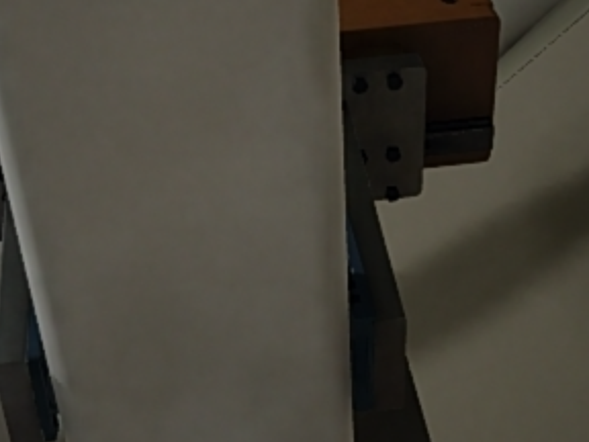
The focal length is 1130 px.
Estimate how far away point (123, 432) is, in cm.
20.3
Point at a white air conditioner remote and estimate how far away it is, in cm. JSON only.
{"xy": [211, 416], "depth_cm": 20.2}
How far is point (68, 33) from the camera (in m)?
0.159
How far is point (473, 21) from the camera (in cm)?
26.9
